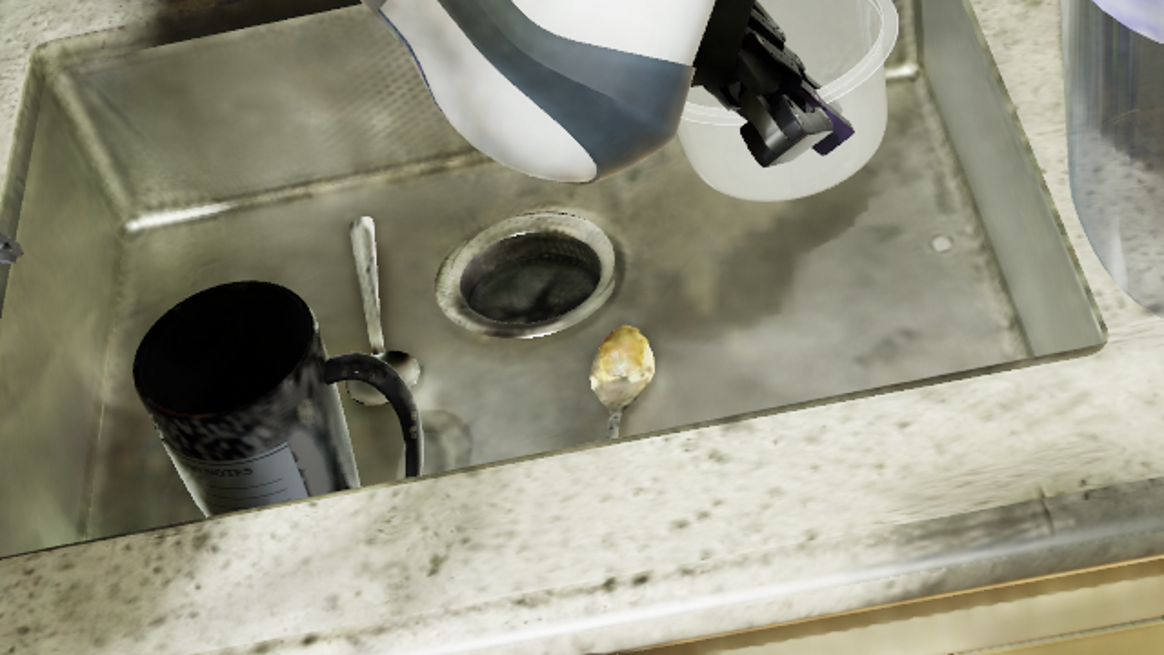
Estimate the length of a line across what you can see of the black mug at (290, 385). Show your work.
Actual size ≈ 11.1 cm
Edges: (149, 413), (390, 366)
Size in pixels = sqrt((390 - 149)^2 + (413 - 366)^2) = 246 px
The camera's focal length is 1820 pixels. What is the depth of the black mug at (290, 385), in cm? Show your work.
Distance from the camera = focal length * actual size / size in pixels = 1820 * 11.1 / 246 = 82.1 cm
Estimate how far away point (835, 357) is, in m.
0.987
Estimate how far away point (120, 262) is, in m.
1.146
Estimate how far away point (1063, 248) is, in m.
0.830
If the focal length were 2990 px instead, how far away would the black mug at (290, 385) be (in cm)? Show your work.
Distance from the camera = focal length * actual size / size in pixels = 2990 * 11.1 / 246 = 134.9 cm
